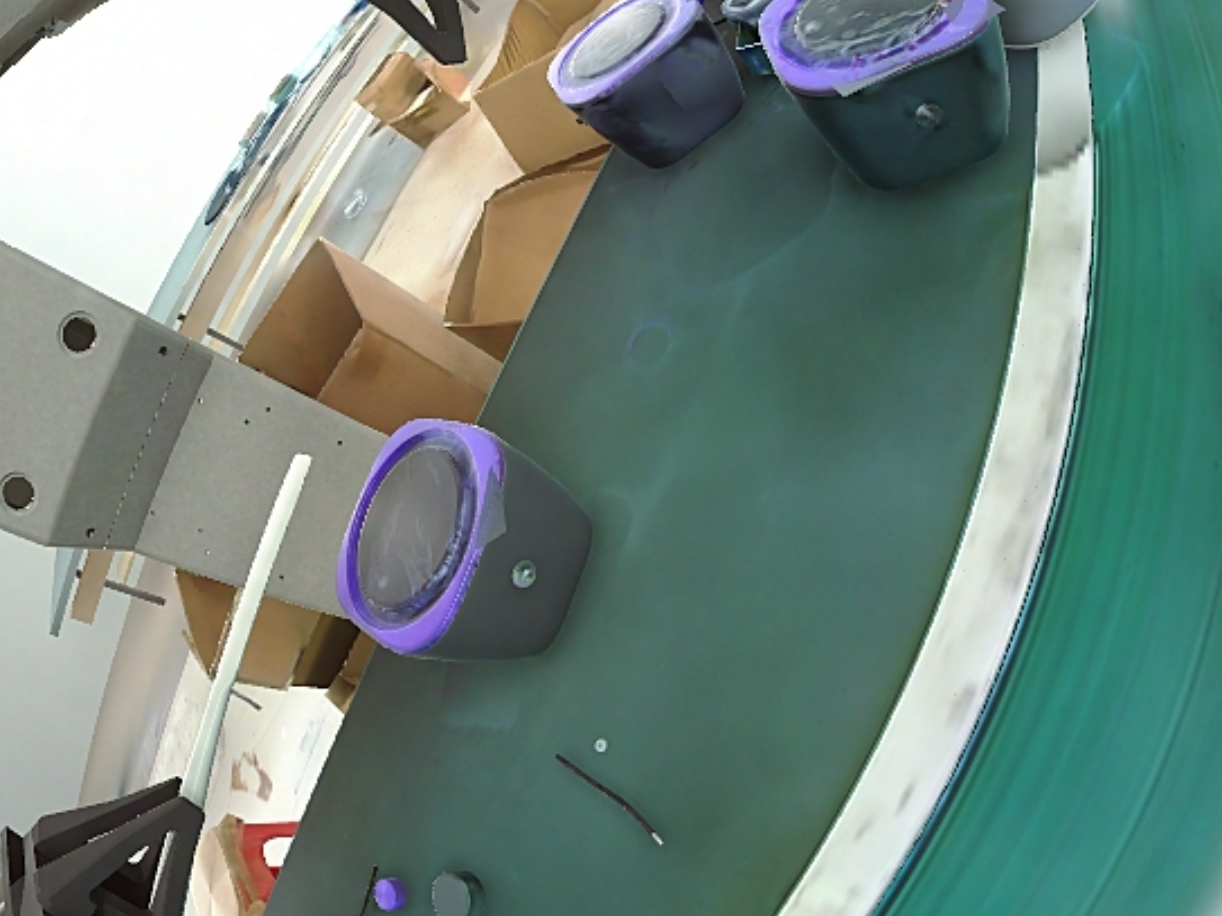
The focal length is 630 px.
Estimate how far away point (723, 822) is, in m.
0.280
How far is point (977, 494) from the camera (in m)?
0.256
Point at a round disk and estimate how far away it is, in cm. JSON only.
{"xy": [466, 896], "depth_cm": 34.4}
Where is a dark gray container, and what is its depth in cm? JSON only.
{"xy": [538, 593], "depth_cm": 36.9}
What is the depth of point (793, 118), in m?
0.427
